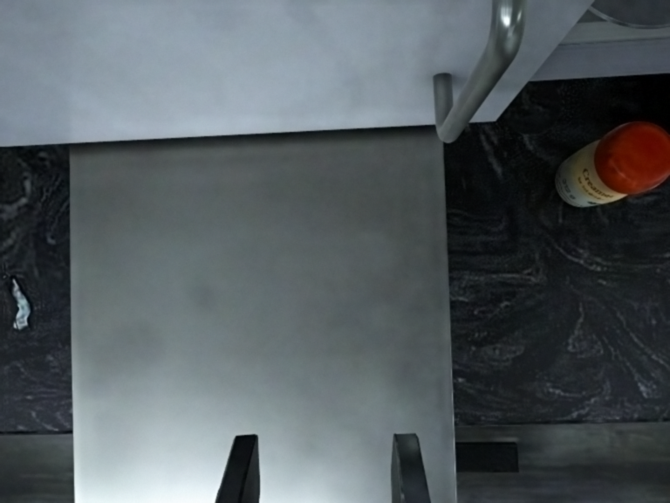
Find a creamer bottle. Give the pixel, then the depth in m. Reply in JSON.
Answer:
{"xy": [583, 189], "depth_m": 0.656}

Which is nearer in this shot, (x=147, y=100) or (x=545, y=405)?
(x=147, y=100)

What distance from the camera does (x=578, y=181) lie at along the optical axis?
2.147ft

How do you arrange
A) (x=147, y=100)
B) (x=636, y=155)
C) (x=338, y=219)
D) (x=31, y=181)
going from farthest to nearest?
(x=31, y=181), (x=636, y=155), (x=338, y=219), (x=147, y=100)

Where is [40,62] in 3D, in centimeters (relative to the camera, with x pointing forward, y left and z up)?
(19.8, 10.8, 6.9)

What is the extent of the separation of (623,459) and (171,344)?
1.639 meters

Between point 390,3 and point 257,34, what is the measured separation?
0.046 meters

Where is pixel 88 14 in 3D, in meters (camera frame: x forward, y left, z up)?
(0.164, 0.075, 0.072)

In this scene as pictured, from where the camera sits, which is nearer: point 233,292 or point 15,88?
point 15,88

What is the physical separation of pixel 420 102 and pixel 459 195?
0.507 metres

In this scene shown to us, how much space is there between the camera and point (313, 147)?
0.311 metres

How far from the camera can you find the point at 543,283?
736 millimetres

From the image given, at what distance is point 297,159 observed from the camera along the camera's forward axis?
31.1 centimetres

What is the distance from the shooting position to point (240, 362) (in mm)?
309

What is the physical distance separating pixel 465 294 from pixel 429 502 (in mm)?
634

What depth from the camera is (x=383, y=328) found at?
304mm

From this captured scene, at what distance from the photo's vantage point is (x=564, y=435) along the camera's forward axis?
1.565 m

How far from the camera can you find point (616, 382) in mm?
724
